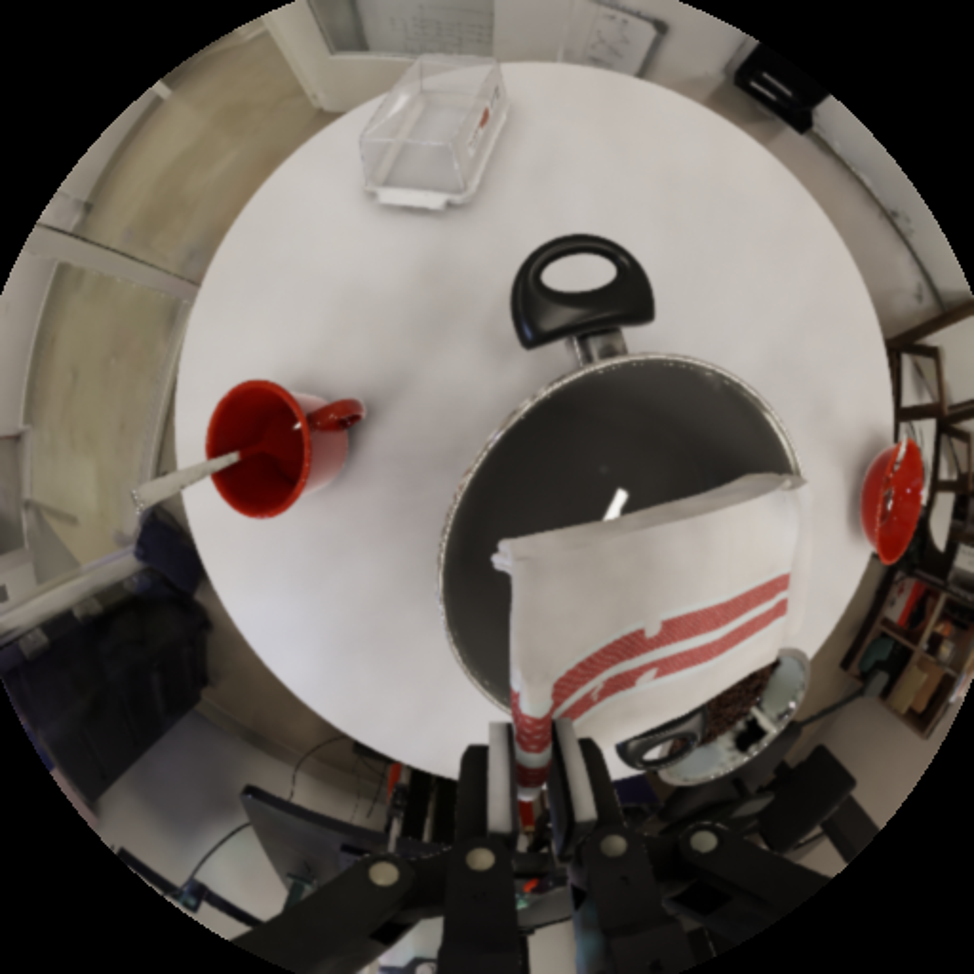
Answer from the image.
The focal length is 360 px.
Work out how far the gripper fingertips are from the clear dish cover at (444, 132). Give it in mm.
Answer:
330 millimetres
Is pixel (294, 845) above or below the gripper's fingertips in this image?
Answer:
below
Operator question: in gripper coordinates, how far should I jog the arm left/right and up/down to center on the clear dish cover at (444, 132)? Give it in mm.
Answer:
left 41 millimetres; up 302 millimetres
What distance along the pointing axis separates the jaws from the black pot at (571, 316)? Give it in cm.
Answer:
9.7 centimetres
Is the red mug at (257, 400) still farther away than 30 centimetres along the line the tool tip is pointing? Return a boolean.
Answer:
false
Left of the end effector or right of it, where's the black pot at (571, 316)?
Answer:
right
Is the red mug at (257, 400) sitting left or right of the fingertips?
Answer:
left
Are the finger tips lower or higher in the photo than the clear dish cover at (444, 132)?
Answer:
lower
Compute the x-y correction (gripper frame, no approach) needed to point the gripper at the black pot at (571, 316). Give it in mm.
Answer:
right 29 millimetres; up 142 millimetres
